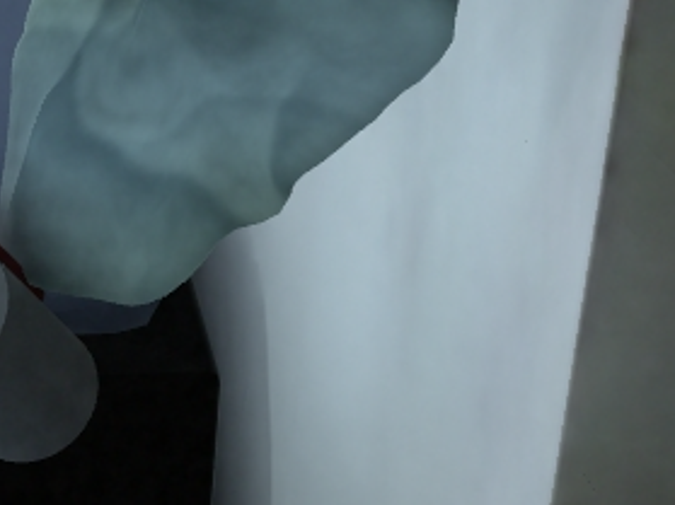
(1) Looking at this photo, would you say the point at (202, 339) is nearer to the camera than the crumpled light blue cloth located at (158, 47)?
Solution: no
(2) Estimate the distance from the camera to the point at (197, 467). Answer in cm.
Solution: Maybe 154.7cm.
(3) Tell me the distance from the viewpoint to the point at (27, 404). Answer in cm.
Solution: About 33.1cm from the camera.
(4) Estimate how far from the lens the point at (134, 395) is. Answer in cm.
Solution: Depth: 151.3cm.
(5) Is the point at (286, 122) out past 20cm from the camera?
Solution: yes
